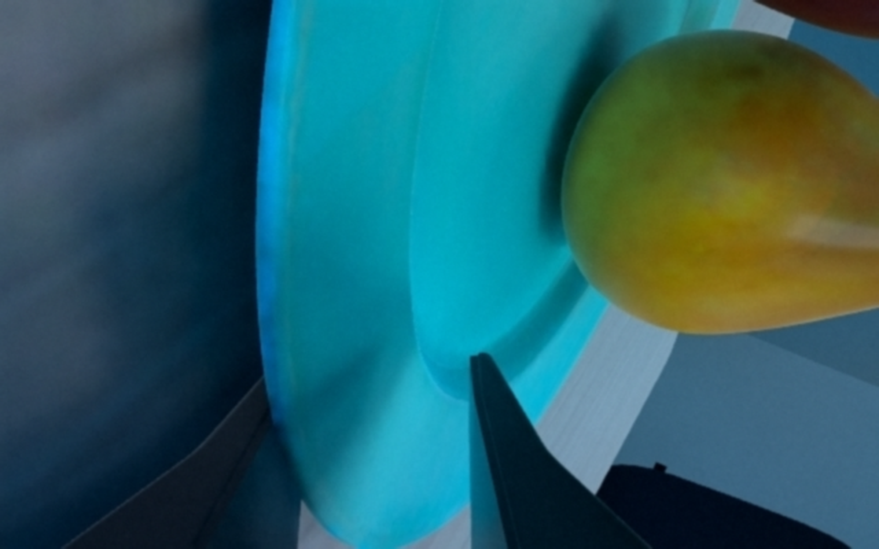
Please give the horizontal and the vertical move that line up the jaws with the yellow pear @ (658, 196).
right: 4.9 cm / up: 1.7 cm

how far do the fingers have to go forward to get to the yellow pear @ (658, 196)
4.9 cm

